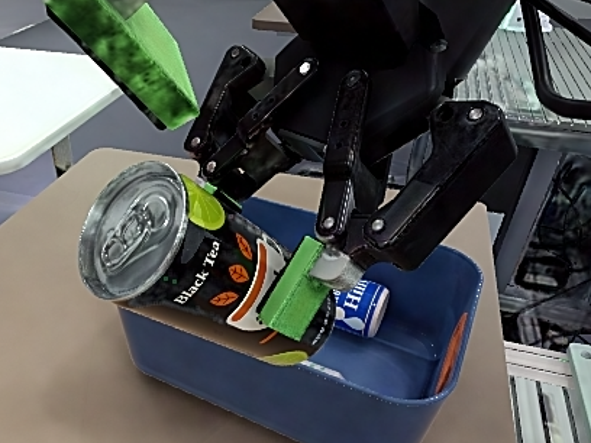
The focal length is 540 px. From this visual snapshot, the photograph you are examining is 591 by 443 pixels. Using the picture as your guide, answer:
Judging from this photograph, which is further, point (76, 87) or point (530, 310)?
point (530, 310)

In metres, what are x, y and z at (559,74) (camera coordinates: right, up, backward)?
(0.781, 0.430, -1.834)

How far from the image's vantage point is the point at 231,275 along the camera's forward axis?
19.2cm

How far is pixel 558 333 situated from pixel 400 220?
184.9 centimetres

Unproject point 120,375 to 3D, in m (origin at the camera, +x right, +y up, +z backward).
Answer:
(-0.159, -0.141, -0.469)

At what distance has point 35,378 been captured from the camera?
0.455 meters

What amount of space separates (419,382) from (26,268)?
44.0 centimetres

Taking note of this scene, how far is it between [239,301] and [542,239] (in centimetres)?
170.5

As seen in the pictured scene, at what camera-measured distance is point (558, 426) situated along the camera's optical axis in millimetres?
651

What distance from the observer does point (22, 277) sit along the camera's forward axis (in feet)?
1.892

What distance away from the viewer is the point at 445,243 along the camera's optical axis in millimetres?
707

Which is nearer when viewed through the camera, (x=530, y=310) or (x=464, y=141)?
(x=464, y=141)

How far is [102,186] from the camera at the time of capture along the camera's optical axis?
770 millimetres

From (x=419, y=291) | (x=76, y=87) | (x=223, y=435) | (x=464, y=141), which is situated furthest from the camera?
(x=76, y=87)

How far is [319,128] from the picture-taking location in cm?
22.7

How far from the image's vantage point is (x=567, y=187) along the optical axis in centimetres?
164.7

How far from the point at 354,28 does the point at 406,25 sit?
19 millimetres
